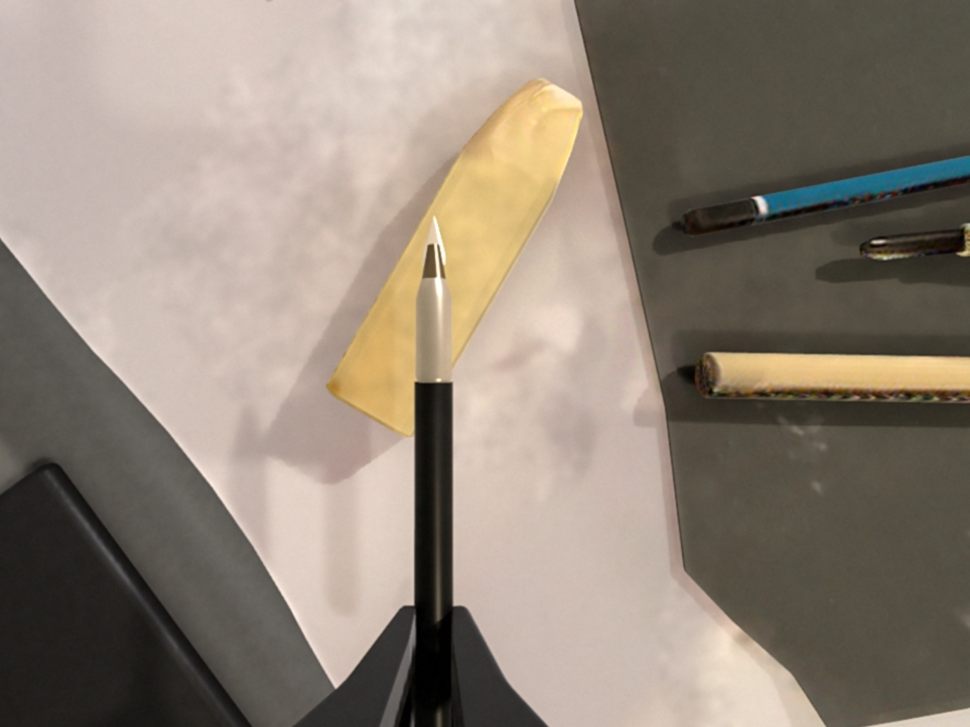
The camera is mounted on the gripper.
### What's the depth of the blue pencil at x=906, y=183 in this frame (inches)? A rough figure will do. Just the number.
6

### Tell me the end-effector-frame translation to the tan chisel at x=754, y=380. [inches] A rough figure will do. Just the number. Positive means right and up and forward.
[3, 2, 2]

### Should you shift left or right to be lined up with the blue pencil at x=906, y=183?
right

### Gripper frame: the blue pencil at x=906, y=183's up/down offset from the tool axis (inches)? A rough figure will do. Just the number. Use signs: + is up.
4

